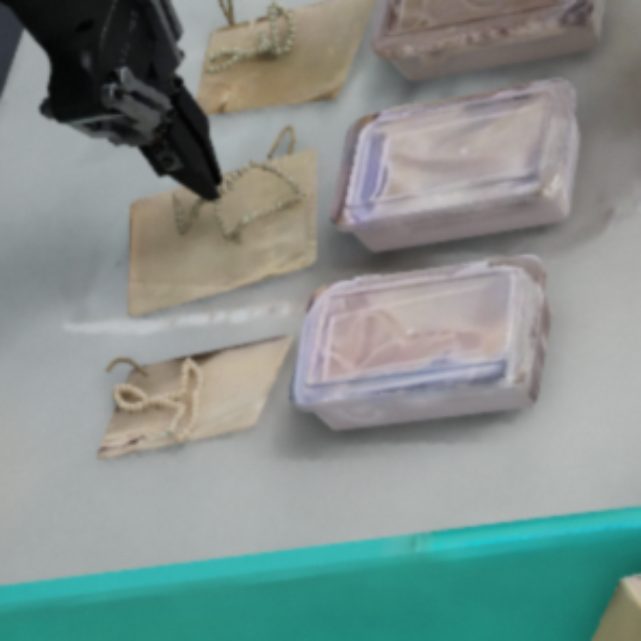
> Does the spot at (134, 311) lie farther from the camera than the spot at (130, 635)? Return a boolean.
true
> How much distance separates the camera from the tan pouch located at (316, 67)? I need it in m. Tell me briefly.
Looks like 1.41 m.
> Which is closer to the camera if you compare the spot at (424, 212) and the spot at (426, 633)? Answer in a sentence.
The nearer one is the spot at (426, 633).
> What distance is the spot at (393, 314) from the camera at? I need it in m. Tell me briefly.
Roughly 1.24 m.
